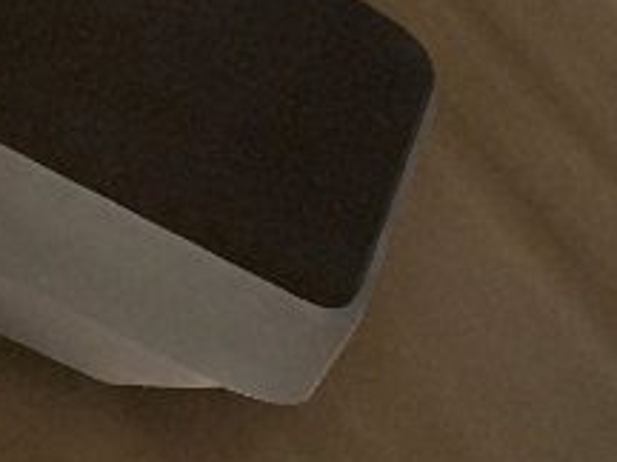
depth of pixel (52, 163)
Its depth is about 39.9 cm.
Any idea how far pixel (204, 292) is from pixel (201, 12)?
Straight line: 3.2 cm.
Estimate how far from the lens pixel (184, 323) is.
Roughly 40.6 cm from the viewpoint.
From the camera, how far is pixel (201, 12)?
The camera is 42.5 cm from pixel (201, 12).
